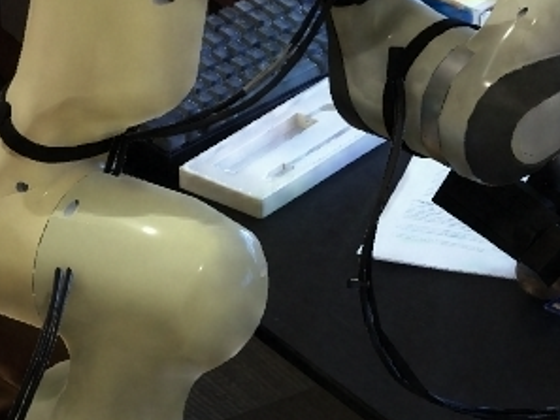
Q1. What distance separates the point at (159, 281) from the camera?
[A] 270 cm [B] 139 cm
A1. [A] 270 cm

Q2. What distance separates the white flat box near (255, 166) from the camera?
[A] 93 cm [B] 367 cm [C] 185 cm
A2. [B] 367 cm

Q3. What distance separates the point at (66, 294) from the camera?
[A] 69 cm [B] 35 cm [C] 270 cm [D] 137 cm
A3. [C] 270 cm

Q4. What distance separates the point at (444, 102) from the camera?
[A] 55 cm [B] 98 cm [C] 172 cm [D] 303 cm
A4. [D] 303 cm

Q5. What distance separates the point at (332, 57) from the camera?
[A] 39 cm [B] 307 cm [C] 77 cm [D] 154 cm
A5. [B] 307 cm

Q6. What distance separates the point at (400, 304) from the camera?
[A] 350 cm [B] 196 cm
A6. [A] 350 cm

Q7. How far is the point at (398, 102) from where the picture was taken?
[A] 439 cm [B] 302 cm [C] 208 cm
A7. [B] 302 cm

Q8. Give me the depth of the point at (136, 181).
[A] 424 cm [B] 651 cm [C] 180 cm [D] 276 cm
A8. [D] 276 cm

